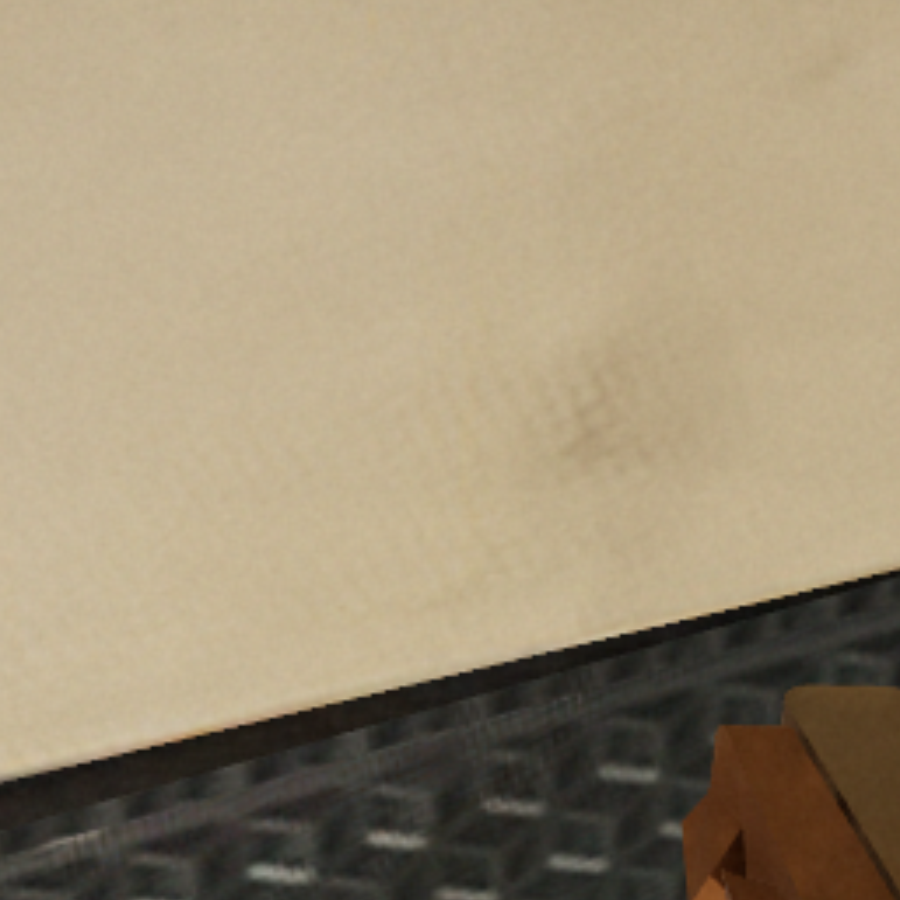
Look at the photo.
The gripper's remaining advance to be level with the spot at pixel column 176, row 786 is 0.07m.
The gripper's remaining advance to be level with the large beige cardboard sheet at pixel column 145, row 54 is 0.06m.
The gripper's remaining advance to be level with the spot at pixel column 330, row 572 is 0.07m.
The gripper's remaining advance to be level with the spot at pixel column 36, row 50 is 0.05m.
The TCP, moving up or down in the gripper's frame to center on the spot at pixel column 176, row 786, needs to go 0.04m down.
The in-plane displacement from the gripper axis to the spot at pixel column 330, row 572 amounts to 0.01m to the right and 0.02m down.
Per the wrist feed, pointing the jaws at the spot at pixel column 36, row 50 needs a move up.
